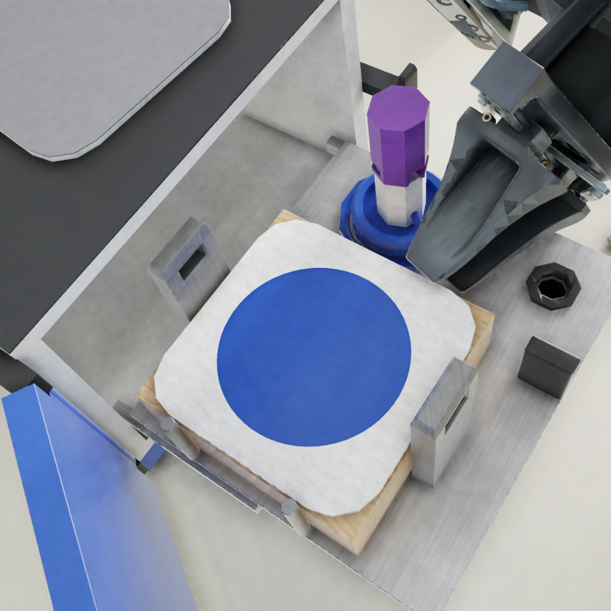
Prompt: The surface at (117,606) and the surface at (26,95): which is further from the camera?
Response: The surface at (26,95).

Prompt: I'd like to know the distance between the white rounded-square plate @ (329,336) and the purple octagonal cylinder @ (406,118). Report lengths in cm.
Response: ~10.6 cm.

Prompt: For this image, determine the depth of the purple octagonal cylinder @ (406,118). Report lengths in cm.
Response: ~33.4 cm.

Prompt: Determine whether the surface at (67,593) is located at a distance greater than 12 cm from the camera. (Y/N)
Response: Y.

